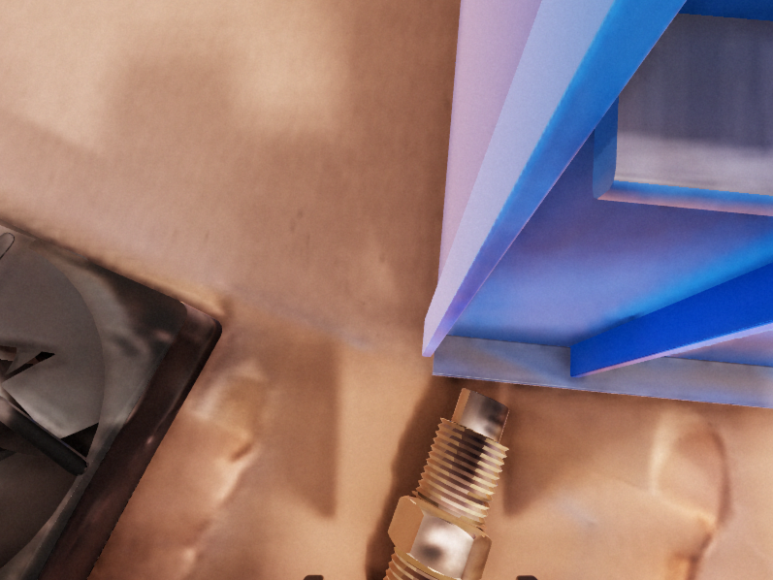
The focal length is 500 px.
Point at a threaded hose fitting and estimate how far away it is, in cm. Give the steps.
Location: (435, 526)
Endpoints: (393, 514), (491, 543)
Apparent size = sqrt((491 - 393)^2 + (543 - 514)^2) = 102 px
True size: about 2.4 cm
Depth = focal length * true size / apparent size = 500 * 2.4 / 102 = 11.8 cm
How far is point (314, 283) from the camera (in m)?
0.148
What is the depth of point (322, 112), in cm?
16.3
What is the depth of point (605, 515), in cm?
13.3
